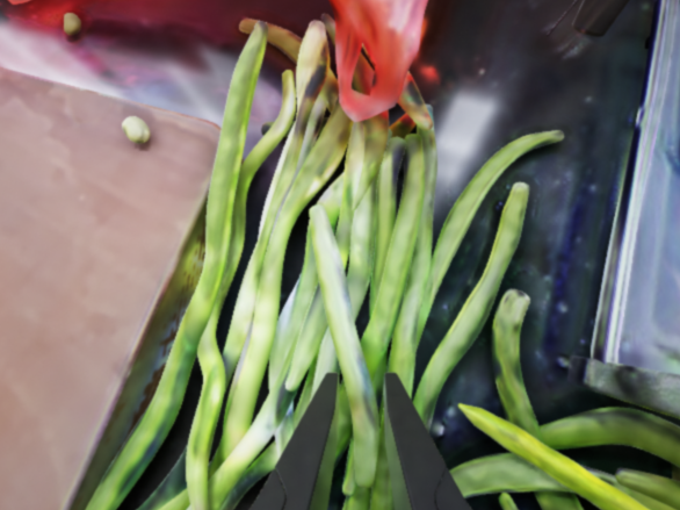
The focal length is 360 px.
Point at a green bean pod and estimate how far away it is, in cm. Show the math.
Pixel: (361, 385)
Endpoints: (322, 205), (373, 482)
Span in pixels = √((373 − 322)² + (482 − 205)²) = 282 px
Real span ≈ 10.0 cm
Depth = focal length × real span ÷ span in pixels = 360 × 10.0 ÷ 282 = 12.8 cm
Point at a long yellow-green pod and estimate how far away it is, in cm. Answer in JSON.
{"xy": [506, 436], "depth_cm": 12.5}
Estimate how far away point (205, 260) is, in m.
0.138
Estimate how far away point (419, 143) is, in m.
0.157
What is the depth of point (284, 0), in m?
0.195
